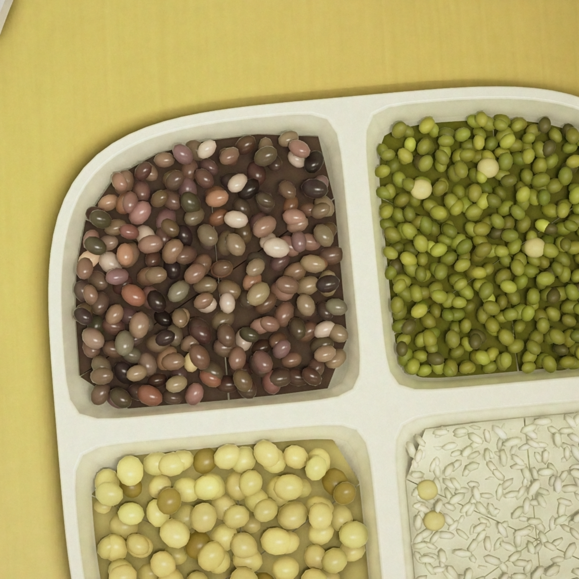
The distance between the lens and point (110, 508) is 57.6 cm.
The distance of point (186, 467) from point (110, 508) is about 2.2 cm.
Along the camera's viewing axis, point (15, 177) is 59.2 cm out.
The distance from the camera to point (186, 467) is 57.5 cm.
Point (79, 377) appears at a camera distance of 57.8 cm.
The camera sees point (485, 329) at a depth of 58.2 cm.
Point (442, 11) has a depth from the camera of 59.7 cm.
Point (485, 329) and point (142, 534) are 10.4 cm apart.
